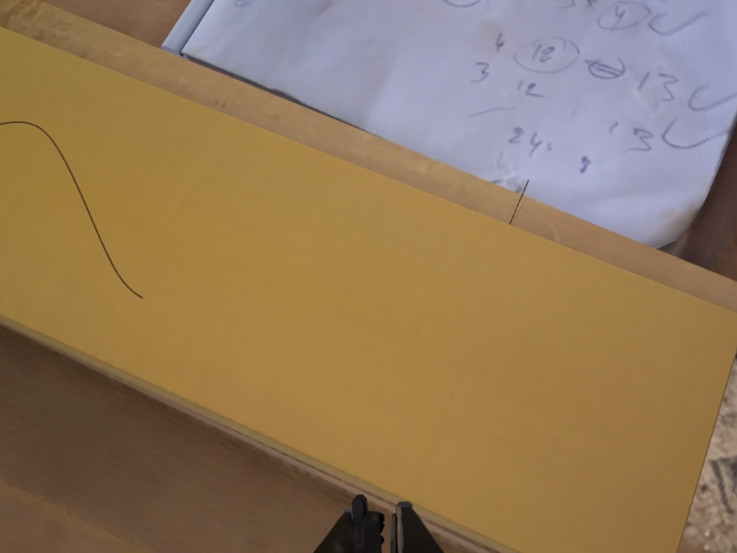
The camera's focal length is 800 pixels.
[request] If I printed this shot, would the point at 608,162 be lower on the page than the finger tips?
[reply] No.
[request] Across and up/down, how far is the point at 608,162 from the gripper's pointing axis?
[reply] The sideways and vertical offset from the gripper's axis to the point at 608,162 is 72 mm to the right and 15 mm down.
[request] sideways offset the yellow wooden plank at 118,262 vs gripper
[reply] For the yellow wooden plank at 118,262: 62 mm to the left.
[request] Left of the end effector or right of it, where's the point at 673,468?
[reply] The point at 673,468? right.
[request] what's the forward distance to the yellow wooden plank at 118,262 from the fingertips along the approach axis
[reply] About 85 mm, forward only.
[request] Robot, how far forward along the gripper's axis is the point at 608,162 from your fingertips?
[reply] About 154 mm, forward only.
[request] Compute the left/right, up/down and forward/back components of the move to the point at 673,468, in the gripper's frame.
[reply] The fingertips will meet the point at 673,468 after a gripper-frame move of 62 mm to the right, 38 mm down and 46 mm forward.
